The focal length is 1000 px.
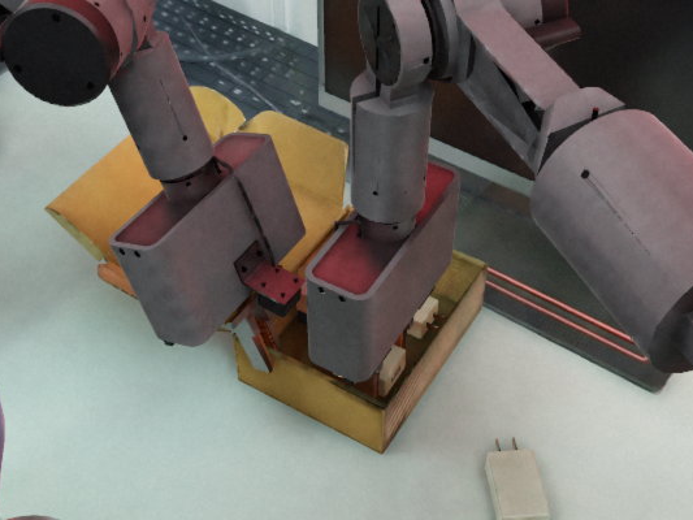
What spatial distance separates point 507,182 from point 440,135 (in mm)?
69

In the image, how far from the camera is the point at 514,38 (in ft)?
1.660

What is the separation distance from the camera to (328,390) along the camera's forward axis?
2.429 feet

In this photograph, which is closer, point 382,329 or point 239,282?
point 382,329

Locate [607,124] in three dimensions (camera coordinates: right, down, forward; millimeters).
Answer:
(112, -58, 434)

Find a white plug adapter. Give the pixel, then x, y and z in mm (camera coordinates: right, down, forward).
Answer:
[515,485], at (120, 160, 716)

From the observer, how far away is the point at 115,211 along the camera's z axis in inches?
32.48

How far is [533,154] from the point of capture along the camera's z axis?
496 millimetres

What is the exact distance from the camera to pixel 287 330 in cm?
83.8

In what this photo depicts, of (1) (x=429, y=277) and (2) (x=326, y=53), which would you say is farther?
(2) (x=326, y=53)

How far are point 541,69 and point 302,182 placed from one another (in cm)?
40.4

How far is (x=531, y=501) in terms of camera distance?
2.320ft

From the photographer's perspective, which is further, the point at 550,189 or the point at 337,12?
the point at 337,12

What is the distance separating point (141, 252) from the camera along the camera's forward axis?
0.630 metres

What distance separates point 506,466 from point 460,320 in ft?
0.432

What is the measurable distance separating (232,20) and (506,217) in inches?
16.00

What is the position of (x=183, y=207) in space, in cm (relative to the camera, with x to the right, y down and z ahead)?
(-10.7, -3.5, 65.7)

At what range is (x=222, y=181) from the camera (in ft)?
2.200
